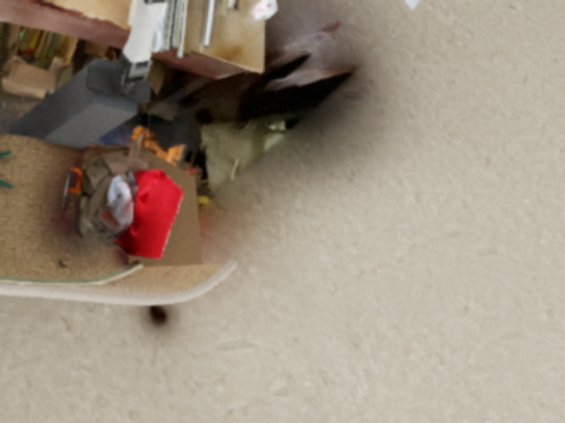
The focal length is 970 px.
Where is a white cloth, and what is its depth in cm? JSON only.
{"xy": [113, 212], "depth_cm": 314.4}
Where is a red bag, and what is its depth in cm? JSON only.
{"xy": [143, 235], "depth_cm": 318.0}
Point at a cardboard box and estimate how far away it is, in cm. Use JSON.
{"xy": [23, 72], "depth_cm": 332.3}
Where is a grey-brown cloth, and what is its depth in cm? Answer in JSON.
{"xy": [121, 166], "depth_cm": 324.0}
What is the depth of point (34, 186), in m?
3.11
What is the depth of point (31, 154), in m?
3.11
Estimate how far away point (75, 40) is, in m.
3.35
